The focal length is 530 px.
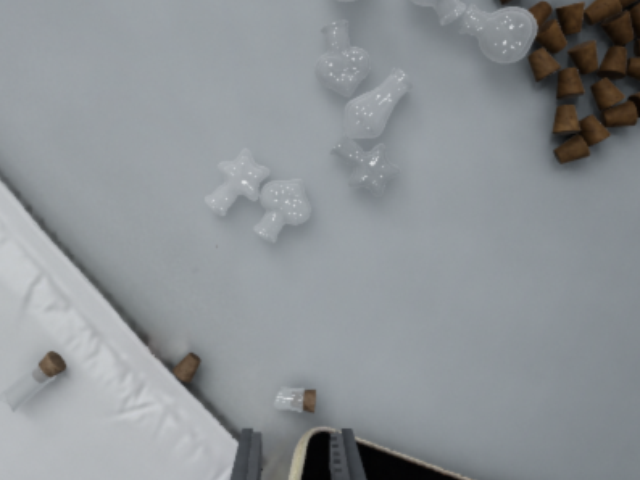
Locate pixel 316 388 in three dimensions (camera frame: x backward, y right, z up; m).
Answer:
(-0.218, -0.002, -0.061)

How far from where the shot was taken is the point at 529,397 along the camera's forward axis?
0.713 feet

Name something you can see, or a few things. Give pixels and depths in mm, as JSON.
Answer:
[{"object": "small clear bottle", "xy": [500, 45], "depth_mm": 175}]

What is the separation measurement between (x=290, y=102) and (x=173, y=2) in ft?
0.19

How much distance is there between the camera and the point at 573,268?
0.678 feet

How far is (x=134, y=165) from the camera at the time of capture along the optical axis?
7.90 inches

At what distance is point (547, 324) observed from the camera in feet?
0.69

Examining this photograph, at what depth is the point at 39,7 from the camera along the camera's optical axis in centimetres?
18.9

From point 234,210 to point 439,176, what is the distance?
3.13 inches

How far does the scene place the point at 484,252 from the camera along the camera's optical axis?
20.6 cm

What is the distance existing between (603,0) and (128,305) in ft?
0.68

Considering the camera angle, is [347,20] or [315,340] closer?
[347,20]

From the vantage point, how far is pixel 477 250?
0.21 metres

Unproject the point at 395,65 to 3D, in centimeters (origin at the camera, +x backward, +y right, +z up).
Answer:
(-19.2, 2.8, 6.4)

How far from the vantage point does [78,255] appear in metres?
0.21

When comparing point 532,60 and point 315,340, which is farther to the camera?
point 315,340
